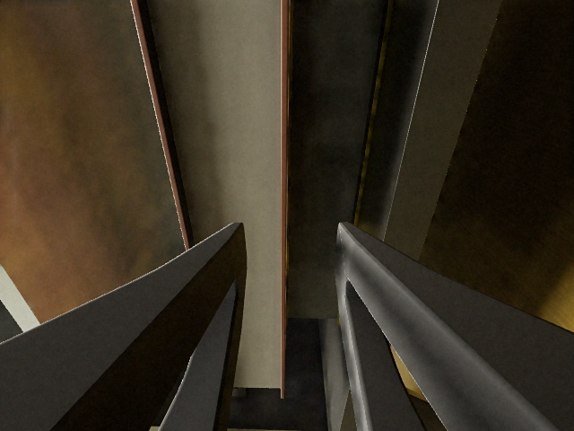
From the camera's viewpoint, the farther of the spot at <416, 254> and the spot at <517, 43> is the spot at <517, 43>.
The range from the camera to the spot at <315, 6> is 11.2cm.
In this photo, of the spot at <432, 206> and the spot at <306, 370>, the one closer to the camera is the spot at <432, 206>.
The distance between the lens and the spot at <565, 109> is 17.2cm.
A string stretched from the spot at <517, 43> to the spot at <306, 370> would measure 33.3cm.
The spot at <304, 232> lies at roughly 16.6cm from the camera.
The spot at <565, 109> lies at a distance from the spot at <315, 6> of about 16.8cm.
